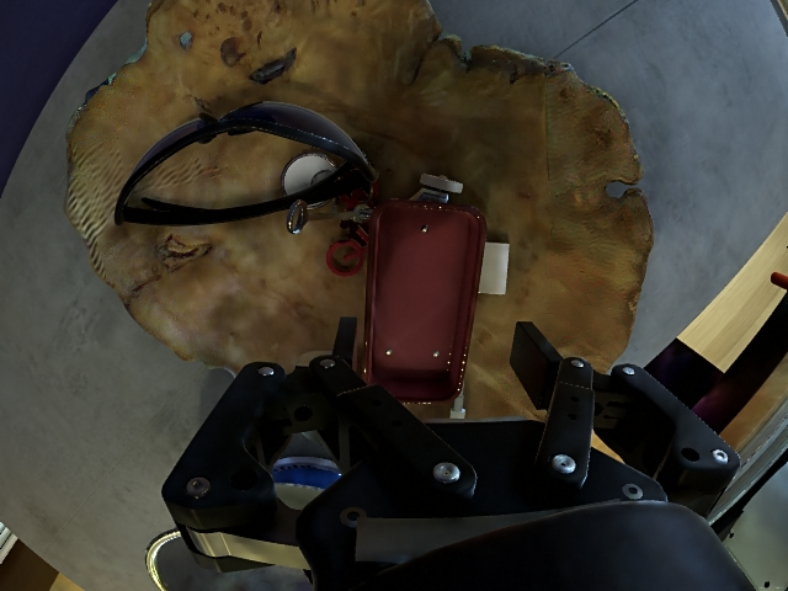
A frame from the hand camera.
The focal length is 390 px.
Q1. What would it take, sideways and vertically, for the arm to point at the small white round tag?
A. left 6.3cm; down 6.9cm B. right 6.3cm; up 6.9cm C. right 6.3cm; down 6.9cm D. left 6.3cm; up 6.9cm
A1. D

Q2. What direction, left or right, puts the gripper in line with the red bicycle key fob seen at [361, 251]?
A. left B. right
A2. A

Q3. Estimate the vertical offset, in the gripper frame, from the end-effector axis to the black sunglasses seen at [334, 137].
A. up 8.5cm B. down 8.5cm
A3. A

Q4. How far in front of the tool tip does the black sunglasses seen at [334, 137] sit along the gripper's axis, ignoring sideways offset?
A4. 2.1cm

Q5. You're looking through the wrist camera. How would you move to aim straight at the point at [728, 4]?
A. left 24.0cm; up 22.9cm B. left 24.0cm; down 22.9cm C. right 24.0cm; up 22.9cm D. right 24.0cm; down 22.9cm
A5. C

